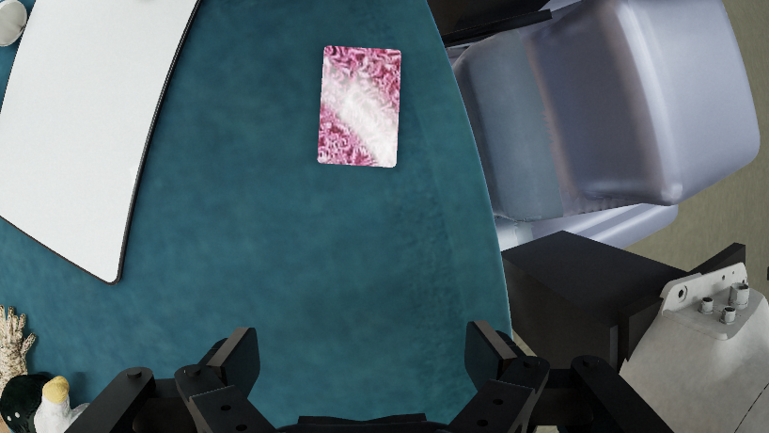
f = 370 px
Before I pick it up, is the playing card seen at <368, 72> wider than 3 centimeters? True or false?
true
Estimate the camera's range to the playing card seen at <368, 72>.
approximately 25 centimeters
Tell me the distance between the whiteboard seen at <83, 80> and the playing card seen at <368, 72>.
approximately 25 centimeters
